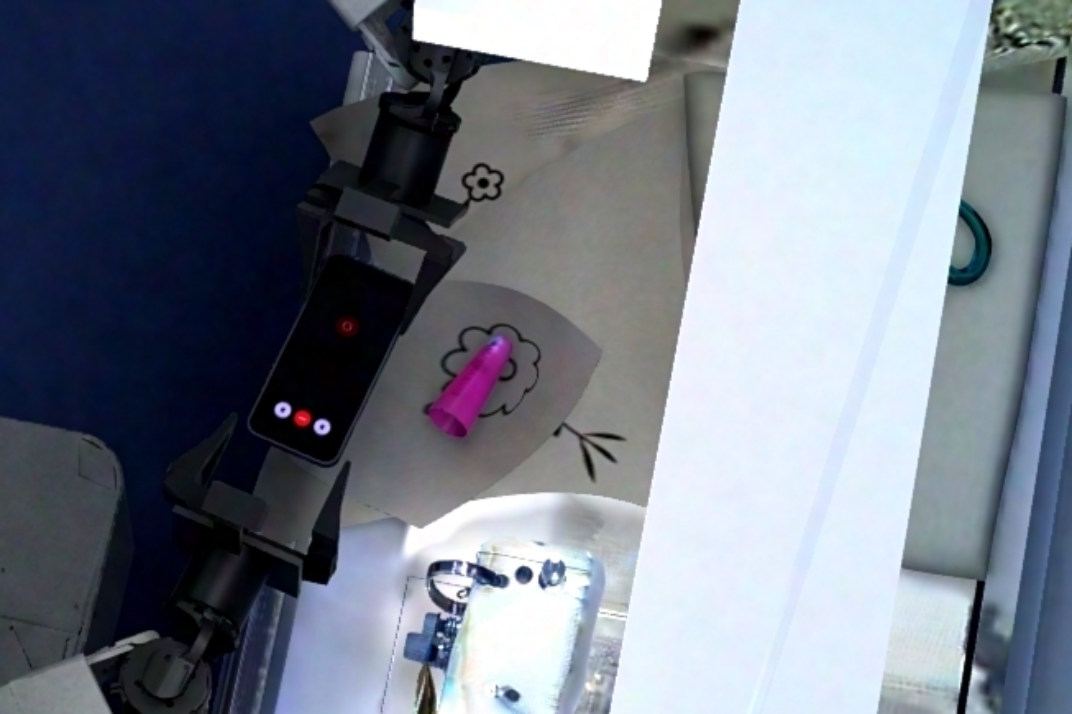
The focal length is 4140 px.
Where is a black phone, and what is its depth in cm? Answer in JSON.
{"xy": [325, 384], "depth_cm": 307.2}
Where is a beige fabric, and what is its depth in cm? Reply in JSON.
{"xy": [621, 214], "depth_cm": 330.8}
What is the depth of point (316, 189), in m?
3.080
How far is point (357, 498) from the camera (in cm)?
322.8
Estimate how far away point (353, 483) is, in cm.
323.2
